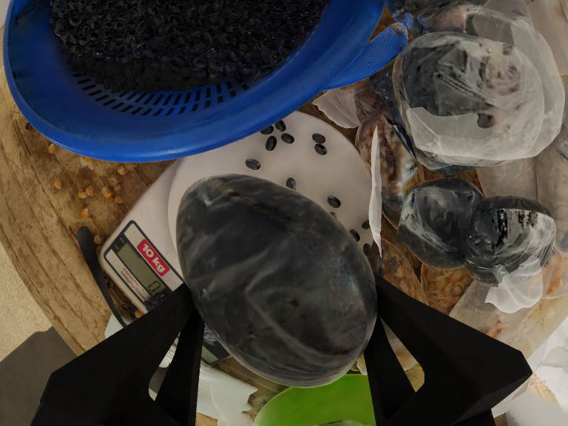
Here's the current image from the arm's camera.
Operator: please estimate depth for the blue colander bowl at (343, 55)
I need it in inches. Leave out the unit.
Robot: 4.3
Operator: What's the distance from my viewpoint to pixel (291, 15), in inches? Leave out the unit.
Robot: 6.2
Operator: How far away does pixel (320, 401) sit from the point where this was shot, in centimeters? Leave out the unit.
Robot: 20.4
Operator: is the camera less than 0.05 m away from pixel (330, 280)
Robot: no
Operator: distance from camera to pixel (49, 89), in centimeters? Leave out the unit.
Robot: 12.1
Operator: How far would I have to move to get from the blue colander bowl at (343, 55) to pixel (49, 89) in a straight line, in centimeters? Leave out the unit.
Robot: 18.3
